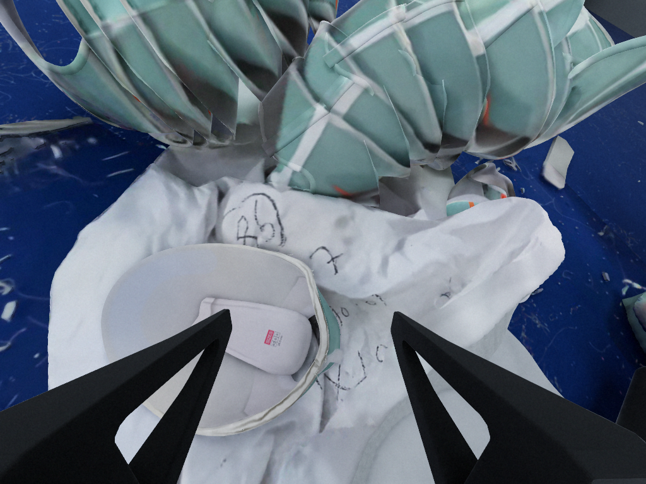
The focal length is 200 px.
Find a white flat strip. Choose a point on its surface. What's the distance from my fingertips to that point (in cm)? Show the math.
Where the fingertips would meet: pixel (312, 320), depth ≈ 11.2 cm
White flat strip: pixel (561, 155), depth ≈ 68.0 cm
Ahead = object depth - fingertip depth = 68.0 - 11.2 = 56.8 cm
Right of the fingertips ≈ 80.7 cm
Down from the fingertips ≈ -33.4 cm
Distance = √(ahead² + right² + down²) = √(56.8² + 80.7² + (-33.4)²) = 104.2 cm
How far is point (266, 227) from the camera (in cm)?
26.8
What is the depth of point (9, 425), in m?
0.04
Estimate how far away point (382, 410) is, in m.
0.27
